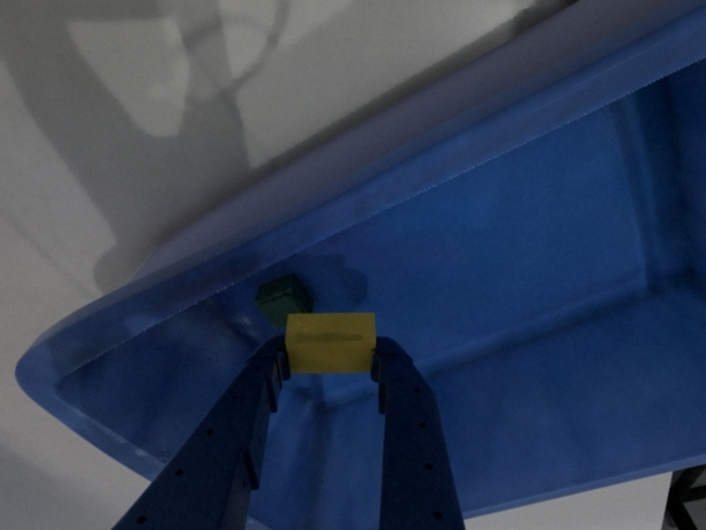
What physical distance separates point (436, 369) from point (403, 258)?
6.5cm

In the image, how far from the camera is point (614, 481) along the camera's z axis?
5.51 inches

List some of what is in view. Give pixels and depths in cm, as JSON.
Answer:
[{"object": "green toy brick", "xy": [282, 301], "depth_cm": 16.1}, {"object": "yellow toy brick", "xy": [332, 330], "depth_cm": 11.8}]

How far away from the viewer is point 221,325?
0.183m

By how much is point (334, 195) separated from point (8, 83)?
11.6 cm

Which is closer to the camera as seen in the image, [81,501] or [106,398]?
[106,398]

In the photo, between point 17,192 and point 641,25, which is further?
point 17,192

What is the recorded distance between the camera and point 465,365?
0.636ft

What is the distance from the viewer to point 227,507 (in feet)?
0.268

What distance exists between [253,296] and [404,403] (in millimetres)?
92

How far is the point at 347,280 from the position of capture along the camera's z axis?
0.557ft

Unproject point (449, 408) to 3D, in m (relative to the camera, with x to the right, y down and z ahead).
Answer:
(0.040, 0.060, 0.184)

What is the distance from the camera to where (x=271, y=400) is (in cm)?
11.4

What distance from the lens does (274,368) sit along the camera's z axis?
0.112 meters

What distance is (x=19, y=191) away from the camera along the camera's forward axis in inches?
5.96

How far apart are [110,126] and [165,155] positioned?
1.7 cm

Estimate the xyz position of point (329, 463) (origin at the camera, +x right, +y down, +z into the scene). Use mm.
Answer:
(-10, 88, 196)

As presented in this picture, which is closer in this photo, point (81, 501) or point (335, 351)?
point (335, 351)
